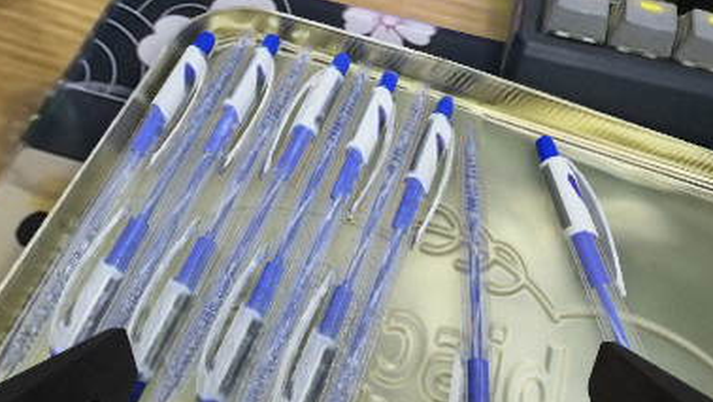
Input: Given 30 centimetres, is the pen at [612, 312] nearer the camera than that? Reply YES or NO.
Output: YES.
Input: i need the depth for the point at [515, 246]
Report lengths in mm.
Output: About 172 millimetres.
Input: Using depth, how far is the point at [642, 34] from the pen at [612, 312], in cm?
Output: About 10.1 centimetres.
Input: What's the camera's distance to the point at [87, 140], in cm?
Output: About 19.1 centimetres.
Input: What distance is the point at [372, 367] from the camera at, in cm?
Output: About 15.5 centimetres.
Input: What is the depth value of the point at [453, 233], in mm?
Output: About 174 millimetres.
